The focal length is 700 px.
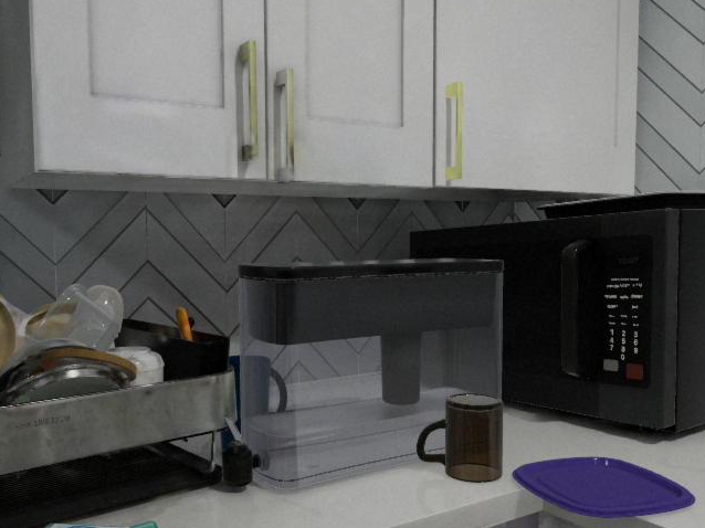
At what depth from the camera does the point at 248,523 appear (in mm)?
707

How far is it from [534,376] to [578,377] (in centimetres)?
8.5

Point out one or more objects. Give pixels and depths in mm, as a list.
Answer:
- brown mug (467, 457): 828 mm
- purple lid (554, 478): 832 mm
- dish rack (176, 403): 765 mm
- large clear container (389, 368): 862 mm
- cabinet door (353, 72): 1034 mm

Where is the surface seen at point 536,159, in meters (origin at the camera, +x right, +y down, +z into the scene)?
(0.325, -0.184, 1.253)

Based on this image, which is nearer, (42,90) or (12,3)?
(42,90)

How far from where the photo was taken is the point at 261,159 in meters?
0.945

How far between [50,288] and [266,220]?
40.7 cm

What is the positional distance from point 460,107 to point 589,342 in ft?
1.349

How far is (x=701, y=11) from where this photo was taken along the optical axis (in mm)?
1317

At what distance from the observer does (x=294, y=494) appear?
788 millimetres

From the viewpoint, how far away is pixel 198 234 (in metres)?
1.244

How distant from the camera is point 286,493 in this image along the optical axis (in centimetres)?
79.1

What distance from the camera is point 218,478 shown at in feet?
2.673

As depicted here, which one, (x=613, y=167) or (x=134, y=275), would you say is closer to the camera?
(x=134, y=275)

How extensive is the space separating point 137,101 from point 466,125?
0.551 m

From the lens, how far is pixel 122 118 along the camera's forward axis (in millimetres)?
837

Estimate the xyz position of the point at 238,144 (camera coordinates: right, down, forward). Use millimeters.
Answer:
(-151, -158, 925)

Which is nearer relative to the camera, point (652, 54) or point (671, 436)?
point (671, 436)
